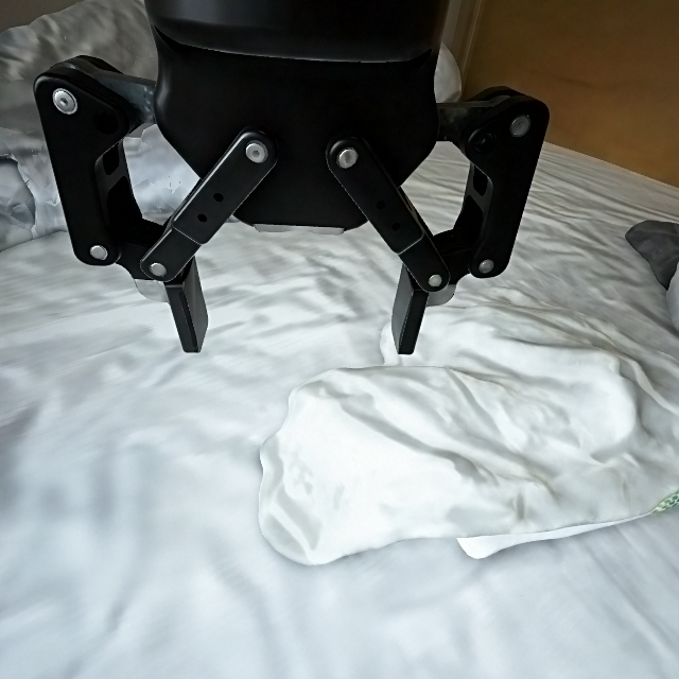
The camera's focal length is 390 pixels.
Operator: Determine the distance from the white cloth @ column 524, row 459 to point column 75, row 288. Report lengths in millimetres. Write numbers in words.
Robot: five hundred fifty-one millimetres
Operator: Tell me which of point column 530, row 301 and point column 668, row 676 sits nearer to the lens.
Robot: point column 668, row 676
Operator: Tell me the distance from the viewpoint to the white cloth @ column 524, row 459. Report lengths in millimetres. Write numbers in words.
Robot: two hundred eighty-six millimetres
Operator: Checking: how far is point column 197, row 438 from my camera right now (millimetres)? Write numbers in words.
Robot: three hundred fifty-two millimetres
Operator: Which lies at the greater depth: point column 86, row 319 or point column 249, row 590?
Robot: point column 86, row 319
